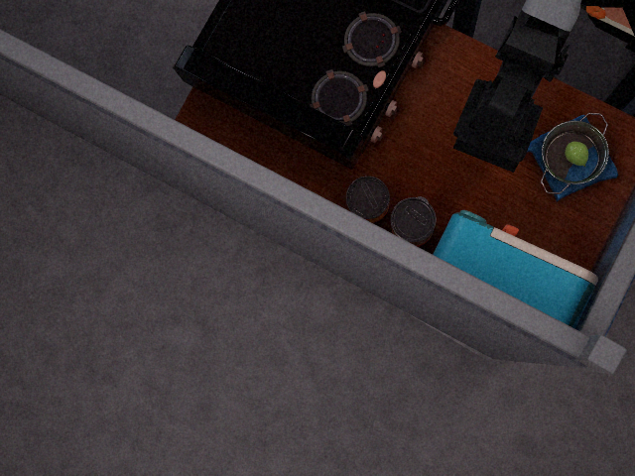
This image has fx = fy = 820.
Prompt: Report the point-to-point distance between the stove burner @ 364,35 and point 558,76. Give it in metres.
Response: About 0.95 m

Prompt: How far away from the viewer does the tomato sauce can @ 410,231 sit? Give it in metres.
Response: About 1.25 m

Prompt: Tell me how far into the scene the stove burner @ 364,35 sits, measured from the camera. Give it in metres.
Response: About 1.31 m

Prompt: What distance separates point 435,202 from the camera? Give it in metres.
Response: About 1.33 m

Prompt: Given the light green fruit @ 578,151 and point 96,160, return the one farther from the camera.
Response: Point 96,160

